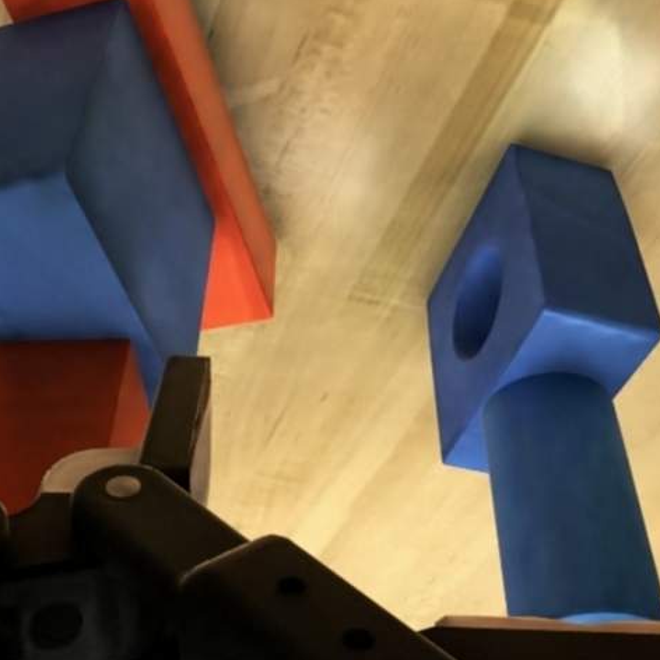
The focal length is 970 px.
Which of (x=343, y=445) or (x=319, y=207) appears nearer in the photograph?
(x=319, y=207)

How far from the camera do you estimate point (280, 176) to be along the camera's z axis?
0.325 meters

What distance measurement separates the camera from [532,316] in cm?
26.9

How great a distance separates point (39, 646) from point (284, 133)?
228mm

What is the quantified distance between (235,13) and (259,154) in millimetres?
50

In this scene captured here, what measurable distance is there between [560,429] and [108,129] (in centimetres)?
14.1

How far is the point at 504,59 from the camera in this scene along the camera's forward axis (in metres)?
0.295

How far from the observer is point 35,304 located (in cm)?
20.9

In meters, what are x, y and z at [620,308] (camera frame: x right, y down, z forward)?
(0.079, -0.006, 0.270)

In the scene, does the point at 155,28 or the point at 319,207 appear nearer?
the point at 155,28

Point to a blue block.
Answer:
(53, 250)

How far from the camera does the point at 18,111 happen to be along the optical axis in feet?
0.682

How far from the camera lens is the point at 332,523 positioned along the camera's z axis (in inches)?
18.52

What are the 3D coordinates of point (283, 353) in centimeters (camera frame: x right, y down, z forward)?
(-1.9, 0.9, 38.6)

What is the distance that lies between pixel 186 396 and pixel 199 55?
0.547 feet

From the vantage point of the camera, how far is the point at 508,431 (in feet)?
0.894

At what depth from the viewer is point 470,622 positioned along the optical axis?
99 mm

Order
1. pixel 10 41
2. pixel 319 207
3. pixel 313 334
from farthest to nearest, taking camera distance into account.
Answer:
1. pixel 313 334
2. pixel 319 207
3. pixel 10 41
